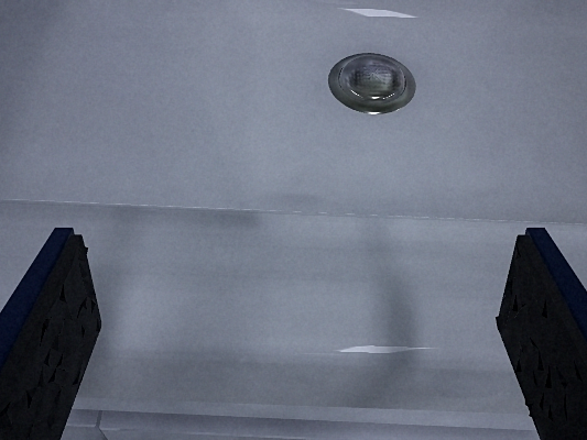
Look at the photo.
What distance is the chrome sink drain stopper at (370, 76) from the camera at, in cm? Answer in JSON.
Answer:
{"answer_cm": 48.7}
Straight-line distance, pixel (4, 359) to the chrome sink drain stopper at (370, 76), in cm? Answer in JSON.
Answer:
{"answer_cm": 42.1}
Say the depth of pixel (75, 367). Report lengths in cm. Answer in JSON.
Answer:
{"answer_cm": 12.6}
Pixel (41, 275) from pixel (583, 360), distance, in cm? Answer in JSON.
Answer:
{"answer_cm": 9.4}
